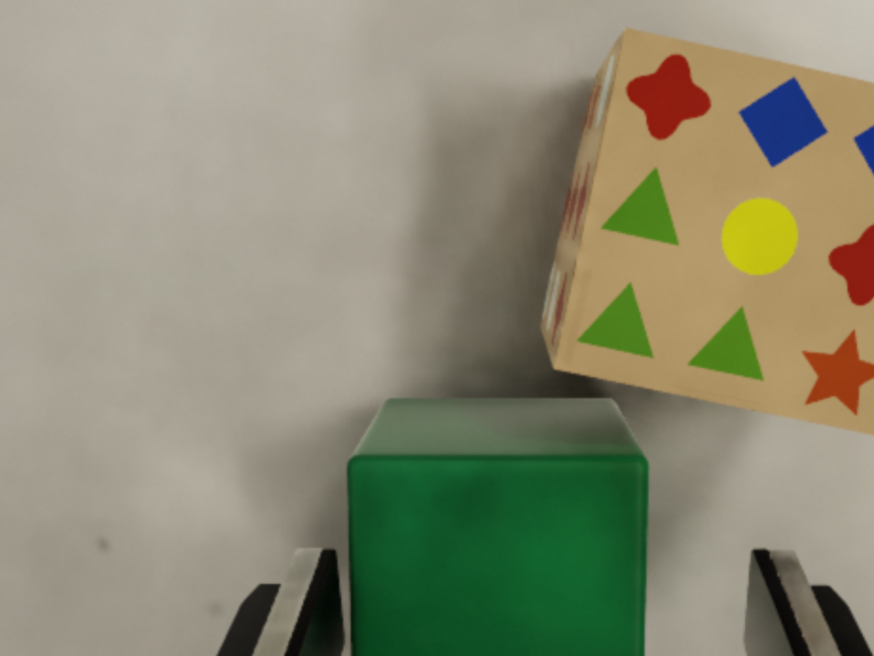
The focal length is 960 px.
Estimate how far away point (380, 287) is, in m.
0.201
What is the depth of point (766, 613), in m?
0.155
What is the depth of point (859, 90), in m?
0.145
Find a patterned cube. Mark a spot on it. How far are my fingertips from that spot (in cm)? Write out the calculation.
Where the fingertips would meet: at (538, 569), depth ~ 17.8 cm
Patterned cube: at (706, 281), depth ~ 14.8 cm
Ahead = object depth - fingertip depth = 14.8 - 17.8 = -3.0 cm
Right of the fingertips ~ 2.6 cm
Down from the fingertips ~ -5.1 cm
Distance = sqrt(ahead**2 + right**2 + down**2) = sqrt((-3.0)**2 + 2.6**2 + (-5.1)**2) = 6.5 cm
